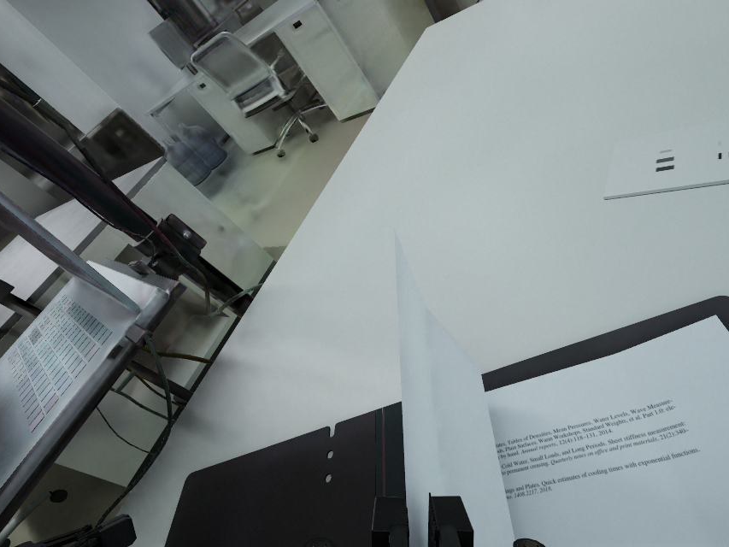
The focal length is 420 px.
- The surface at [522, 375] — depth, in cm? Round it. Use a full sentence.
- In this image, the depth of the surface at [522, 375] is roughly 30 centimetres.
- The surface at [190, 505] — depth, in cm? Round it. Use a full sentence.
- In this image, the depth of the surface at [190, 505] is roughly 42 centimetres.
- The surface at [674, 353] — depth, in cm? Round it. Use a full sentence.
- In this image, the depth of the surface at [674, 353] is roughly 24 centimetres.
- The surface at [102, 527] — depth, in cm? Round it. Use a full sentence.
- In this image, the depth of the surface at [102, 527] is roughly 30 centimetres.
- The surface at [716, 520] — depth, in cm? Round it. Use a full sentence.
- In this image, the depth of the surface at [716, 520] is roughly 19 centimetres.
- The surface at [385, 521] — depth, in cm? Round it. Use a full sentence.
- In this image, the depth of the surface at [385, 521] is roughly 10 centimetres.
